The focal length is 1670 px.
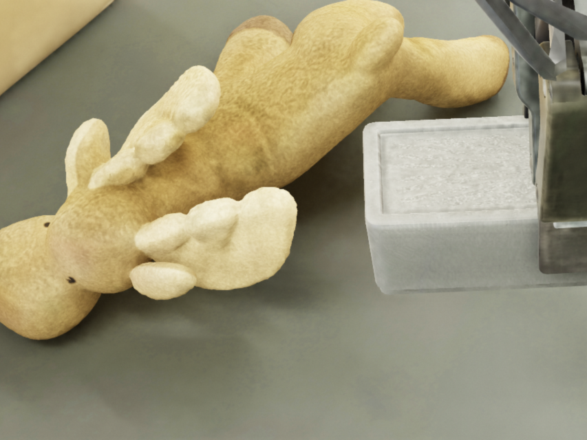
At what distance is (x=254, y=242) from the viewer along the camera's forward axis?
0.60 m

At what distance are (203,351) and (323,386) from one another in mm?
49

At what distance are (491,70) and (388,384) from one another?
15.7 cm

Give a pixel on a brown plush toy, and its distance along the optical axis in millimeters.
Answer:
(276, 128), 632 millimeters

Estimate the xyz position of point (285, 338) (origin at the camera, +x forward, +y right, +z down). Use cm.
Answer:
(62.5, -0.3, 4.4)

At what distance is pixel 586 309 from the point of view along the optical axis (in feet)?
2.04

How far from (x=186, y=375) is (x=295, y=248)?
0.07 m

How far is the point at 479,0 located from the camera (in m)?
0.33

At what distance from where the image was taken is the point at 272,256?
60.4cm

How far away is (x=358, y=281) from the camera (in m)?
0.64

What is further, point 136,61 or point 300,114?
point 136,61

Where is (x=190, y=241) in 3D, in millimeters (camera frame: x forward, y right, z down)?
(603, -37, 8)

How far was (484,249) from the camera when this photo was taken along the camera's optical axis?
487 mm

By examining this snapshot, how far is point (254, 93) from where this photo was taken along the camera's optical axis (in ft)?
2.11

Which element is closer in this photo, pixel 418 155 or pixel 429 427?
pixel 418 155

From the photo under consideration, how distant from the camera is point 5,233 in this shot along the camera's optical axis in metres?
0.63

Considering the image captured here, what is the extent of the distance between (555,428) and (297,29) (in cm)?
19.1

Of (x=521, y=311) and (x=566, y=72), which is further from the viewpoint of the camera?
(x=521, y=311)
